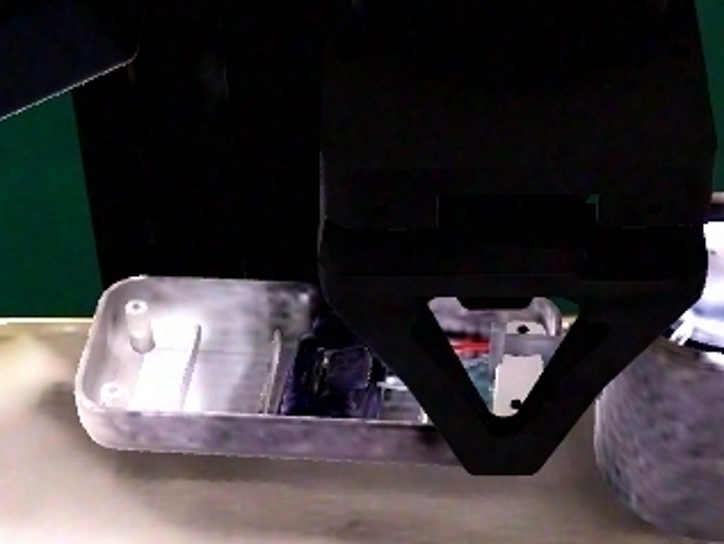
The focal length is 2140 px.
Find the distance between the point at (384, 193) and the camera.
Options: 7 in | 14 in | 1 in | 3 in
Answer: 14 in
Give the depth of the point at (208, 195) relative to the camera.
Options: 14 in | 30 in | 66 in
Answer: 30 in
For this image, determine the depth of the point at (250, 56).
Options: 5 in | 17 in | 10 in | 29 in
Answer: 29 in
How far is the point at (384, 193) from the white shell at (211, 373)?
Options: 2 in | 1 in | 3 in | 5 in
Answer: 5 in
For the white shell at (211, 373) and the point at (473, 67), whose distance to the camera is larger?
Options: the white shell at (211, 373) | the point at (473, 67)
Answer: the white shell at (211, 373)
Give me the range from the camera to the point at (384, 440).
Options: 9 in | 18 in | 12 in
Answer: 18 in
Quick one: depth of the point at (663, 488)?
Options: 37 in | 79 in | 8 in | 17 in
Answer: 17 in
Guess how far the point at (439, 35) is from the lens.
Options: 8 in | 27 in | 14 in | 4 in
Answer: 14 in
